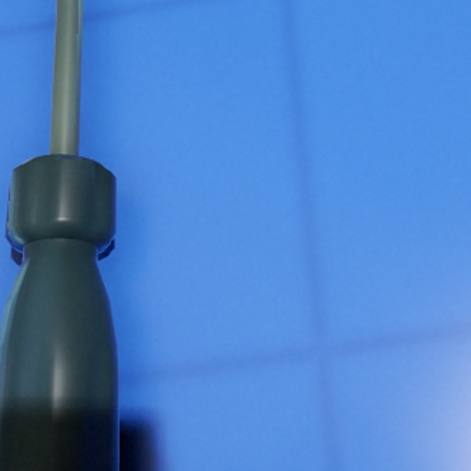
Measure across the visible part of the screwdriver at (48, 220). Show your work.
True span ≈ 2.1 cm
Edges: (6, 220), (116, 220)
Span in pixels = 116 - 6 = 110 px
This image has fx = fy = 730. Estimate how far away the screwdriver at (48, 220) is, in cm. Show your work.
Distance = focal length * true span / span in pixels = 730 * 2.1 / 110 = 13.9 cm
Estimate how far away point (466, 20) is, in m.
0.168
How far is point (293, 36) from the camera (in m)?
0.172
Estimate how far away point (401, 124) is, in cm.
16.0
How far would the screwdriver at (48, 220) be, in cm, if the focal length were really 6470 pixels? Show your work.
Distance = focal length * true span / span in pixels = 6470 * 2.1 / 110 = 123.5 cm
